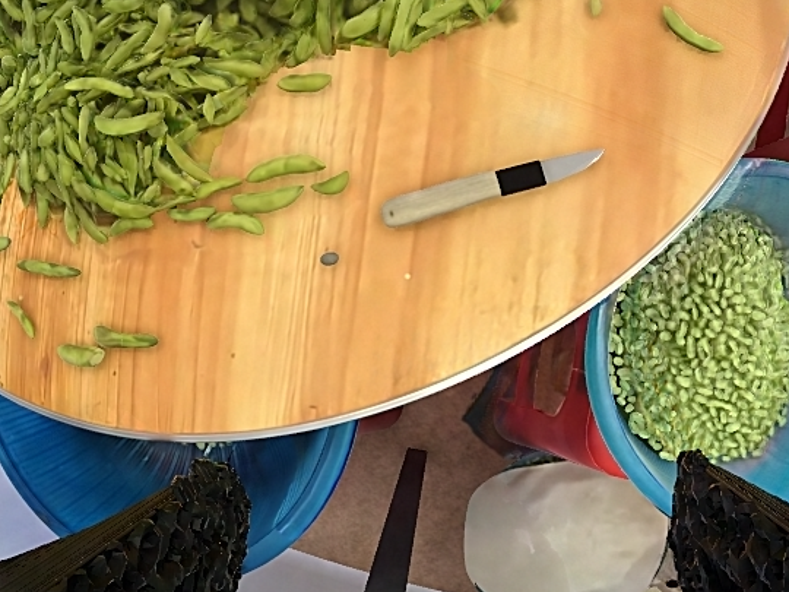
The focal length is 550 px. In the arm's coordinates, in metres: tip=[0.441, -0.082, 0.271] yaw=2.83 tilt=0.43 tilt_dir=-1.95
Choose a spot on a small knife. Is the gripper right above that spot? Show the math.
Small knife: at (487, 183)
Spot straight below the gripper: (450, 357)
Error right in the picture: about 0.026 m
Error up in the picture: about 0.114 m
Picture right, in the arm's axes = (cos(yaw), sin(yaw)) = (cos(2.83), sin(2.83)) = (-0.952, 0.307)
Picture up, in the arm's axes = (-sin(yaw), cos(yaw)) = (-0.307, -0.952)
Move = error right * picture right + error up * picture up = 0.026 * (-0.952, 0.307) + 0.114 * (-0.307, -0.952) = (-0.060, -0.101) m
New position = tip + move = (0.441, -0.082) + (-0.060, -0.101) = (0.381, -0.183) m
Distance to move = sqrt((-0.060)^2 + (-0.101)^2) = 0.117 m
Lined up (within 0.02 m)? 0.117 >= 0.02, so no
